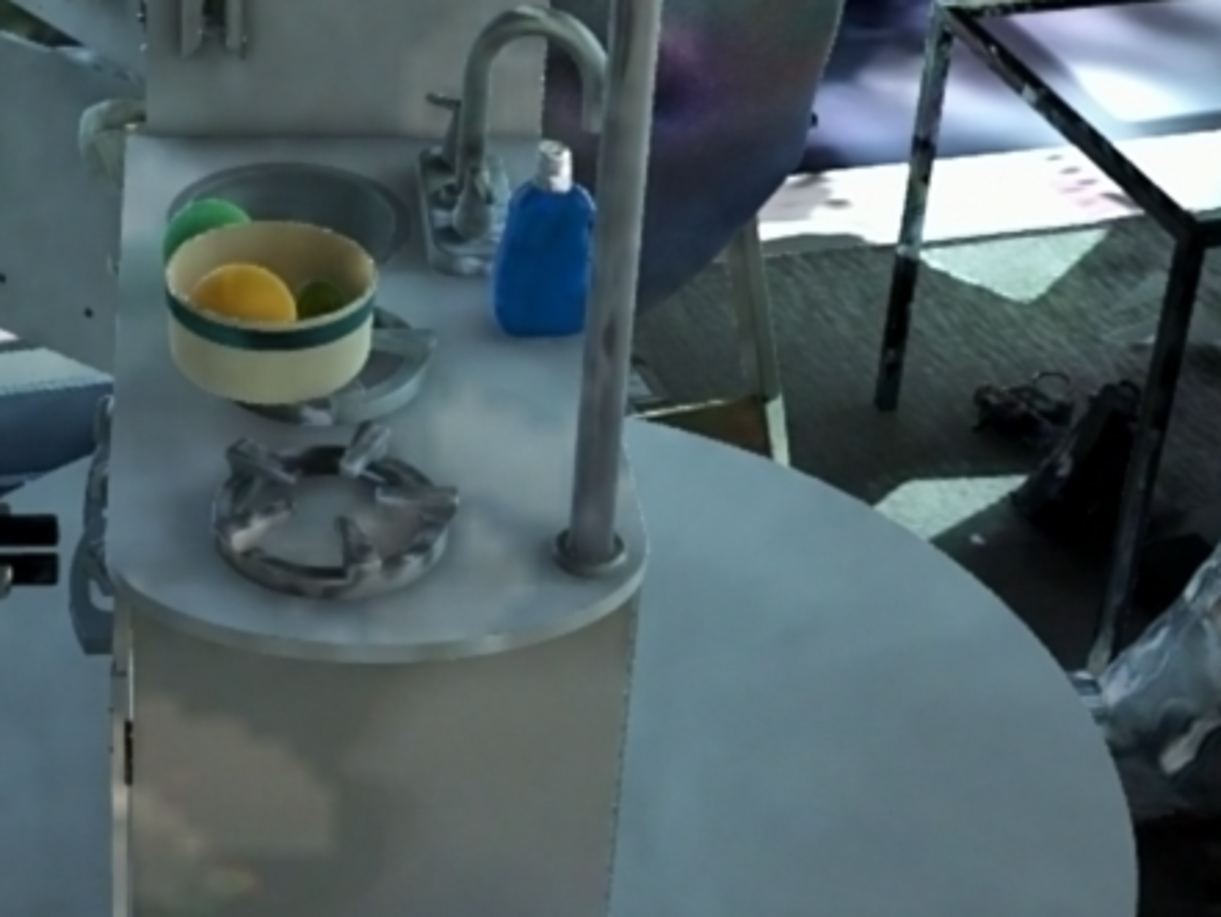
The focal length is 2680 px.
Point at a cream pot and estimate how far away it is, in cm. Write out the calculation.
Location: (261, 349)
Endpoints: (169, 312), (372, 312)
Apparent size = 372 − 169 = 203 px
True size ≈ 11.8 cm
Distance = focal length × true size / apparent size = 2680 × 11.8 / 203 = 155.8 cm
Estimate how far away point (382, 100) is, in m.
1.916
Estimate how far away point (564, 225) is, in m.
1.654
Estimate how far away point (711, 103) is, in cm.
305.0
